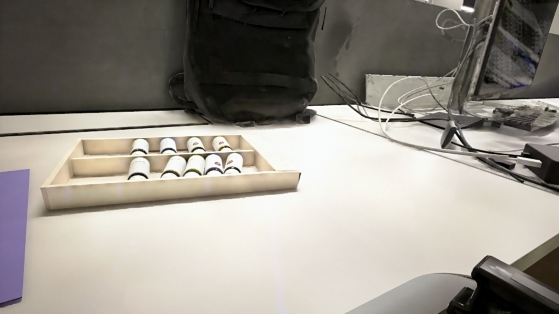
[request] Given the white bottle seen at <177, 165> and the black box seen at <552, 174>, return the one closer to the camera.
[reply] The white bottle.
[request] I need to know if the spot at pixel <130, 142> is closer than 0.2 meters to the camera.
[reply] No.
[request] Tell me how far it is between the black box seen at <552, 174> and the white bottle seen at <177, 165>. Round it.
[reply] Roughly 0.58 meters.
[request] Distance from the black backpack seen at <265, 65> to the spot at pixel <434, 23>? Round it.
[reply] Roughly 0.94 meters.
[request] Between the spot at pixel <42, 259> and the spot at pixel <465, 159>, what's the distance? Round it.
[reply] Roughly 0.67 meters.
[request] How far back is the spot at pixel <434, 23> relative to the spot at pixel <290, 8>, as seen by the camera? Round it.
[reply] Roughly 0.57 meters.
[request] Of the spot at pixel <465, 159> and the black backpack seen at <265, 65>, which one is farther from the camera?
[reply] The black backpack seen at <265, 65>.
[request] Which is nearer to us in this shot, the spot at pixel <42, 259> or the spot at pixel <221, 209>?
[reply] The spot at pixel <42, 259>.
